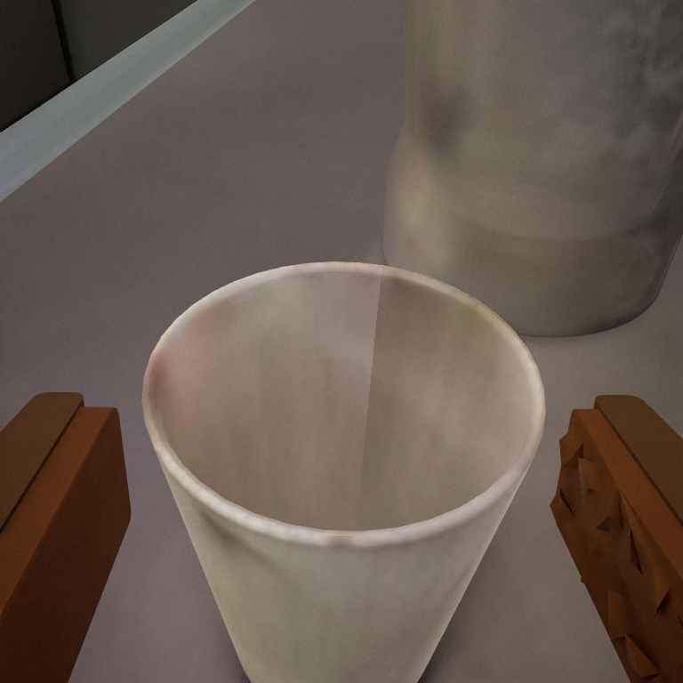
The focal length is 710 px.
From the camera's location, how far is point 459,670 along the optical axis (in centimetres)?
15.1

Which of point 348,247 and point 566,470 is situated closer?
point 566,470

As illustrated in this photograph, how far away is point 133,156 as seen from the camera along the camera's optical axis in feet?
1.083

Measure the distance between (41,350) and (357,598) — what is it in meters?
0.164

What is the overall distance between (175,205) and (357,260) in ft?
0.275

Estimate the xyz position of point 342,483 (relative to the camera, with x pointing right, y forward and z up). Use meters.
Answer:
(0.000, 0.161, -0.032)

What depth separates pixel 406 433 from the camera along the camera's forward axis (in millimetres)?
147

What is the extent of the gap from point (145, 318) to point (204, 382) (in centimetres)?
12.1

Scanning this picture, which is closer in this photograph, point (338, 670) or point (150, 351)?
point (338, 670)

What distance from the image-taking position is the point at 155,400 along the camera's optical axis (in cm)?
10.3

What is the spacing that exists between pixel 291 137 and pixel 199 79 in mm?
93

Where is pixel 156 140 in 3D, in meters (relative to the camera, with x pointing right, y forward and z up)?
(-0.089, 0.344, 0.097)

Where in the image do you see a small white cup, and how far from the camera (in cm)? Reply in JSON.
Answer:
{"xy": [352, 471], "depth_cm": 15.9}

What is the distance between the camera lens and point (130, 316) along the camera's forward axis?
0.240 meters

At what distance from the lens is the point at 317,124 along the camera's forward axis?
0.363 metres

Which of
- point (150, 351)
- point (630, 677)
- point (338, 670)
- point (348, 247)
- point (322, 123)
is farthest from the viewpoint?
point (322, 123)

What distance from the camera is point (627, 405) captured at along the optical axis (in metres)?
0.062

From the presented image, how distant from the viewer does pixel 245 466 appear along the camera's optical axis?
0.145 m
